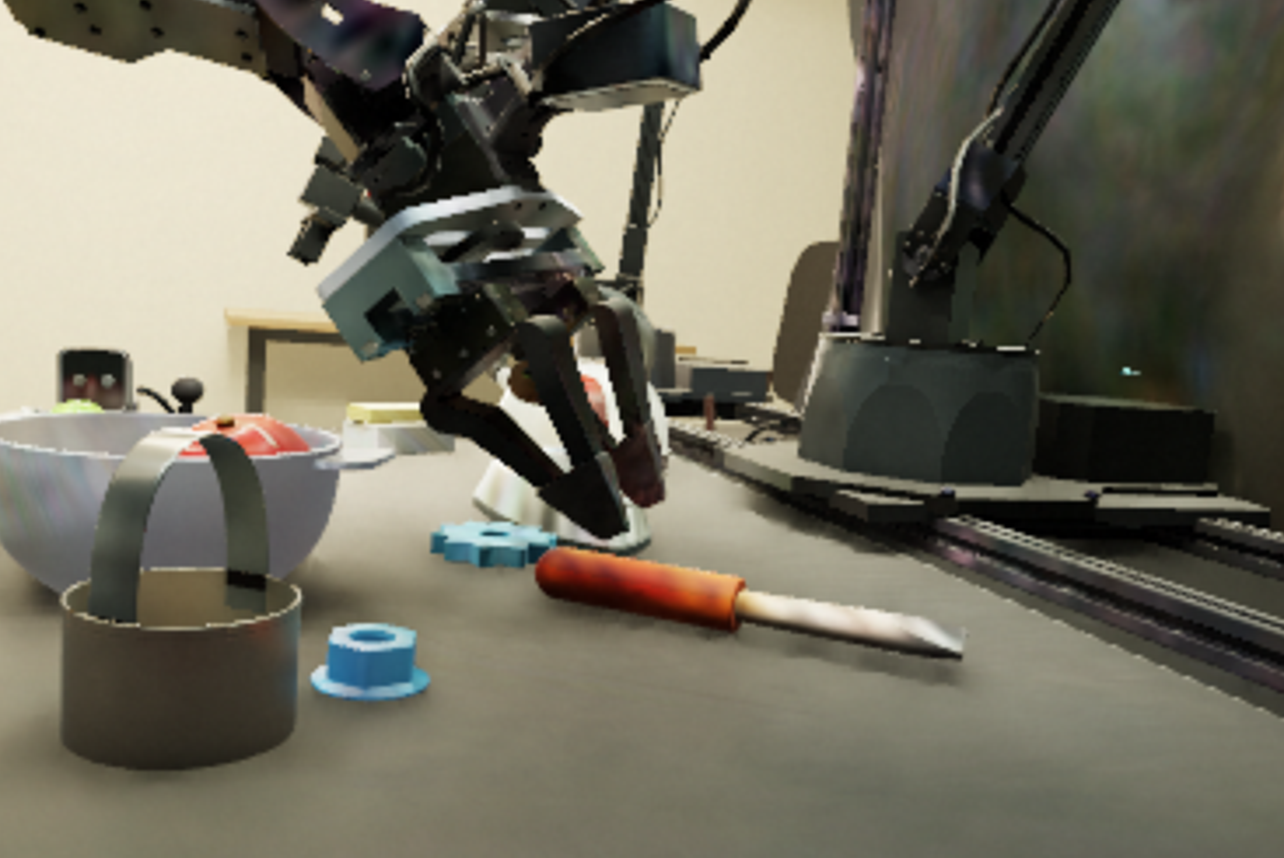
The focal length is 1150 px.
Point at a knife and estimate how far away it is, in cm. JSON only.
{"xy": [662, 604], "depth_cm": 40.7}
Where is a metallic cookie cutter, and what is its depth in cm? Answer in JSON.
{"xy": [152, 698], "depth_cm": 25.6}
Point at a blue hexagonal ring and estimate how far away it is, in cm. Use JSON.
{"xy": [393, 656], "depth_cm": 31.7}
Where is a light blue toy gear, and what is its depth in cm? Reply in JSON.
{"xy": [523, 548], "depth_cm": 47.3}
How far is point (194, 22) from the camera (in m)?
0.40
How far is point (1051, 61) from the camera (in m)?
0.61
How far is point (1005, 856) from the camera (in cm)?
25.3
